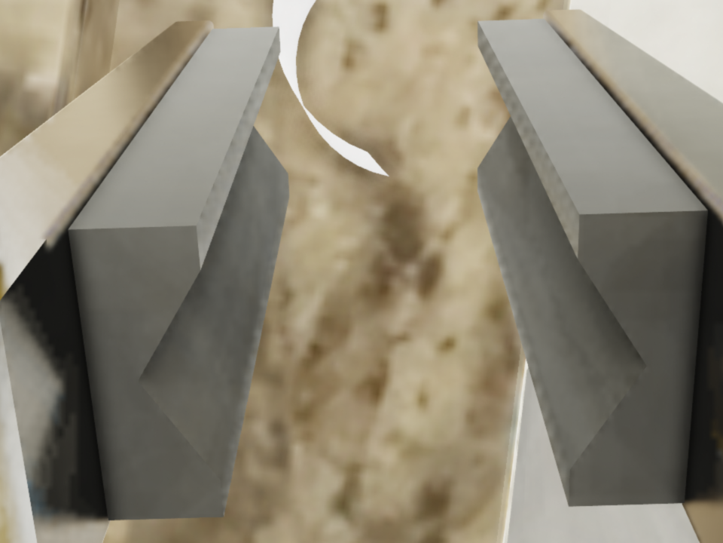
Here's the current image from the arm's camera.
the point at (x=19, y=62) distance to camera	17.9cm.
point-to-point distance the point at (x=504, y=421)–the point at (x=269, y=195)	9.0cm.
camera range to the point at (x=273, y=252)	11.4cm.
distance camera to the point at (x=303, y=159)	20.0cm.
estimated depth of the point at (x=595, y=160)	7.7cm.
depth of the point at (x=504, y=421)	19.8cm.
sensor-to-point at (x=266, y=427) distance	19.8cm.
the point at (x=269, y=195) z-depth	12.2cm.
